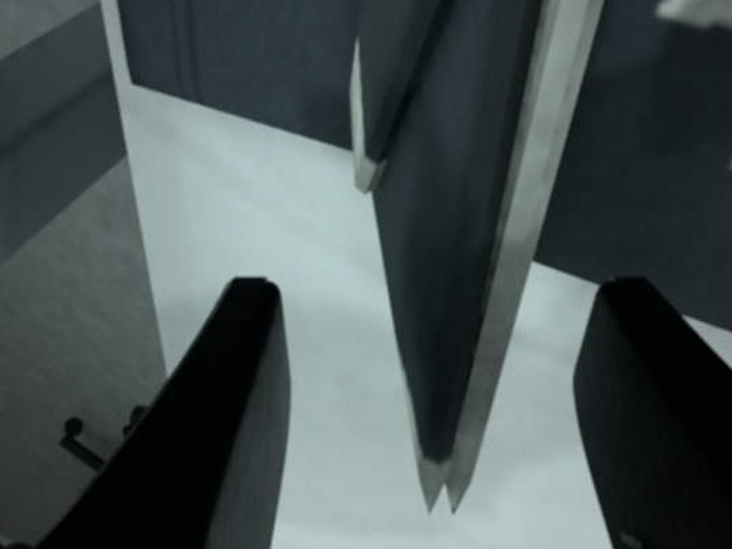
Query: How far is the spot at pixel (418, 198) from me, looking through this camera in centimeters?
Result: About 9.8 centimetres
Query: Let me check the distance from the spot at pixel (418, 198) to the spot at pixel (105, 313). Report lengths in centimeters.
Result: About 175.4 centimetres
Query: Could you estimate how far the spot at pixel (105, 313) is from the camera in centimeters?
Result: About 172.1 centimetres
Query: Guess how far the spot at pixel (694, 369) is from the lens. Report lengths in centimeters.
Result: About 7.0 centimetres
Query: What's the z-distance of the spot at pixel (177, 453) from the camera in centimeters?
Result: About 6.1 centimetres
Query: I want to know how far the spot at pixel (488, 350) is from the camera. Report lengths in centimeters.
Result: About 8.6 centimetres
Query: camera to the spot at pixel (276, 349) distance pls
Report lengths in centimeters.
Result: About 8.3 centimetres
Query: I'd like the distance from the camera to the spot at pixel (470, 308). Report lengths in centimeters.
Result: About 8.1 centimetres
